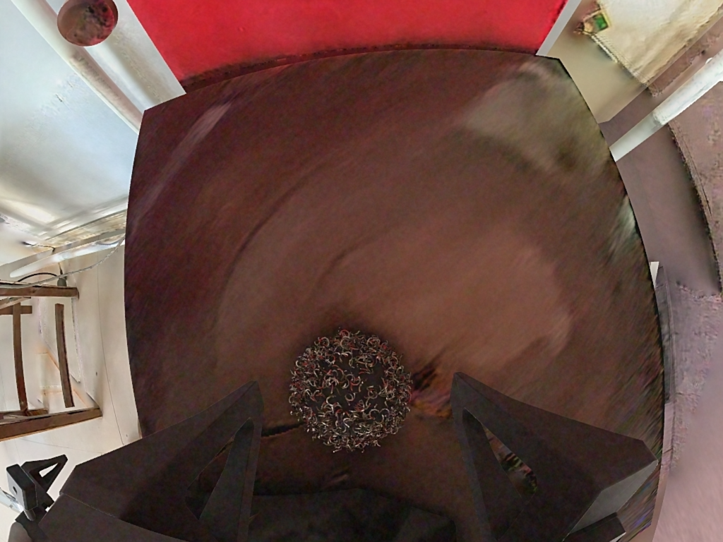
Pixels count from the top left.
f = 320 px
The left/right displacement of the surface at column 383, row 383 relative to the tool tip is 1 cm to the right.
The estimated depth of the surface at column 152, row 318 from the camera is 15 cm.
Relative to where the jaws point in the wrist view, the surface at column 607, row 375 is 3 cm down.
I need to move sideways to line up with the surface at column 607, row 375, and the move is 16 cm to the right.
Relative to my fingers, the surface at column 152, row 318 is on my left.
